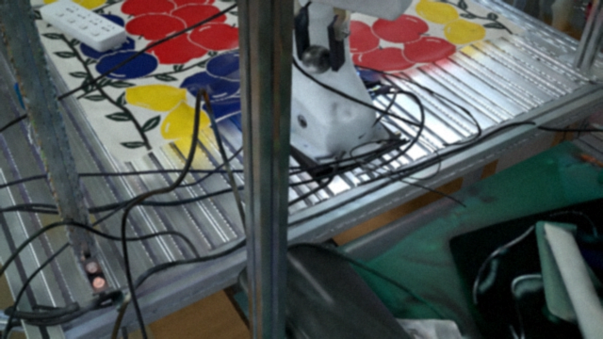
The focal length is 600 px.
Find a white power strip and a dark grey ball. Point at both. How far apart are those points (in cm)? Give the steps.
White power strip: pixel (66, 12), depth ≈ 129.7 cm
Dark grey ball: pixel (313, 62), depth ≈ 64.5 cm
Gap across the image ≈ 56.4 cm
Depth gap = 129.7 - 64.5 = 65.2 cm
Straight-line distance = sqrt(gap across the image^2 + depth gap^2) = sqrt(56.4^2 + 65.2^2) = 86.2 cm
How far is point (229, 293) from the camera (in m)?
1.784
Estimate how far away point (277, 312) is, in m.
0.633
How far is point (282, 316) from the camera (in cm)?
64.3
